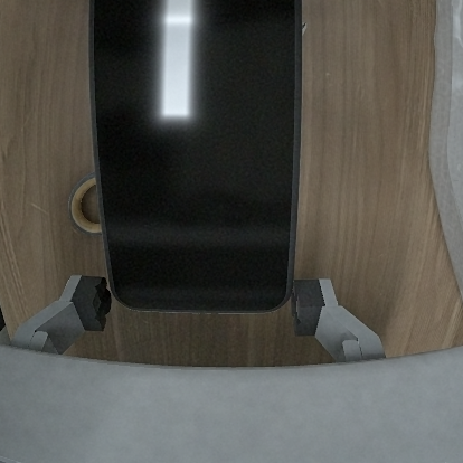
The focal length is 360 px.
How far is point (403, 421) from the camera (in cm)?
7.6
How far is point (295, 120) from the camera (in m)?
0.12
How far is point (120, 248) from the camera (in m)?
0.14
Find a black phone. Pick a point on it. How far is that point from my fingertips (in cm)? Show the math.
Where the fingertips would meet: at (198, 288), depth ~ 14.7 cm
Black phone: at (177, 136), depth ~ 12.3 cm
Ahead = object depth - fingertip depth = 12.3 - 14.7 = -2.4 cm
Right of the fingertips ~ -0.5 cm
Down from the fingertips ~ -5.9 cm
Total distance = sqrt(ahead**2 + right**2 + down**2) = sqrt((-2.4)**2 + (-0.5)**2 + (-5.9)**2) = 6.4 cm
